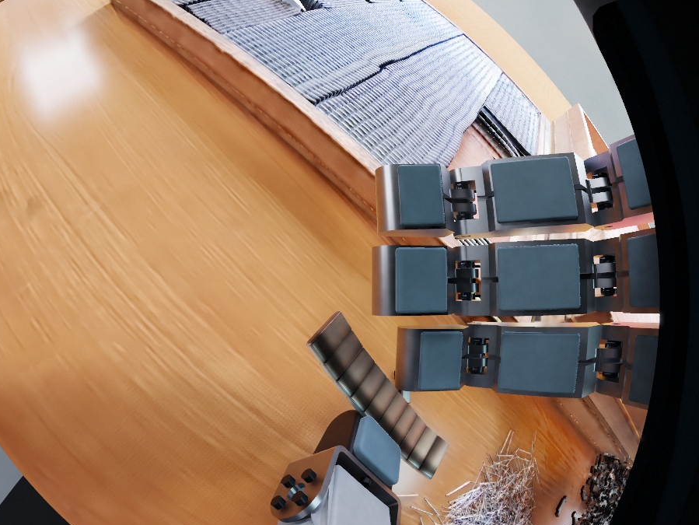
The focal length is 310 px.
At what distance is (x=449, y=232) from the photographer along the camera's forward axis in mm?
113

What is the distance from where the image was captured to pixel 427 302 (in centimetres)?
10.3

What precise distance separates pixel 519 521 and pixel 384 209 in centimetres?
23.1

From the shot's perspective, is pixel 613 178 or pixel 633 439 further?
pixel 633 439

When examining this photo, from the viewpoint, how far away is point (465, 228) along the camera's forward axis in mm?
112

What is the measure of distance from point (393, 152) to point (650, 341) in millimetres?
158

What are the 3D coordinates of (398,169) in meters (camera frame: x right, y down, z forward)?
(0.017, -0.033, 0.106)

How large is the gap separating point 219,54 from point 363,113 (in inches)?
3.77

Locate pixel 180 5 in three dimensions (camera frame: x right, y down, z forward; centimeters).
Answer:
(-11.6, -17.5, 14.2)

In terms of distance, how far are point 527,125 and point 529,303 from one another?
32.9cm

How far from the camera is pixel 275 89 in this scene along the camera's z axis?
149 millimetres

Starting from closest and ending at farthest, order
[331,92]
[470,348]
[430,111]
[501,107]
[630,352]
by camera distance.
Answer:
[630,352] < [470,348] < [331,92] < [430,111] < [501,107]

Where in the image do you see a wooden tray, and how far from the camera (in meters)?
[224, 54], 0.145 meters

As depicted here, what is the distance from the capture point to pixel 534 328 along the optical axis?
0.100m

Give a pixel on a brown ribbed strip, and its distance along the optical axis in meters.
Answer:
[367, 393], 0.103 meters

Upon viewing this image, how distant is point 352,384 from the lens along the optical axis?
3.94 inches

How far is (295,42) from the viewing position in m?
0.175

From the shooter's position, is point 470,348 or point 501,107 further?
point 501,107

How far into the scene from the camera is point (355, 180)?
16.9cm
